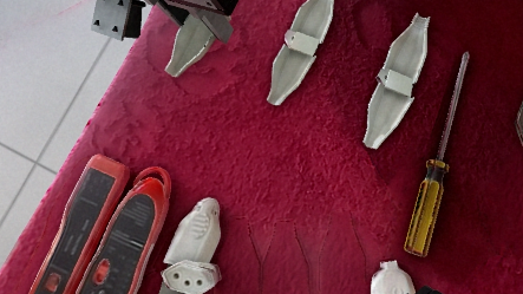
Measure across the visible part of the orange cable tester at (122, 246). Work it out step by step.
Actual size ≈ 4.2 cm
Edges: (102, 237), (148, 258)
Apparent size = sqrt((148 - 102)^2 + (258 - 237)^2) = 51 px
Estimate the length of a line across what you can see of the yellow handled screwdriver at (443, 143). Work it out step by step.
Actual size ≈ 17.7 cm
Edges: (414, 254), (468, 51)
Apparent size = sqrt((468 - 414)^2 + (254 - 51)^2) = 210 px
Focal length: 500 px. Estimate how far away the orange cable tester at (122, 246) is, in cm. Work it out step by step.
Distance from the camera = focal length * actual size / apparent size = 500 * 4.2 / 51 = 41.2 cm
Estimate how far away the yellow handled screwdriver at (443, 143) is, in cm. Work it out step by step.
Distance from the camera = focal length * actual size / apparent size = 500 * 17.7 / 210 = 42.1 cm
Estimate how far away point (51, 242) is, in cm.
42.9
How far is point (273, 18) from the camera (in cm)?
46.7
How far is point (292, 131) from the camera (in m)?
0.44
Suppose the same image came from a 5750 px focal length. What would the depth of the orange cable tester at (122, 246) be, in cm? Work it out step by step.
Distance from the camera = focal length * actual size / apparent size = 5750 * 4.2 / 51 = 473.5 cm
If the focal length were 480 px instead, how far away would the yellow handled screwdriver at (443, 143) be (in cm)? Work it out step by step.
Distance from the camera = focal length * actual size / apparent size = 480 * 17.7 / 210 = 40.5 cm
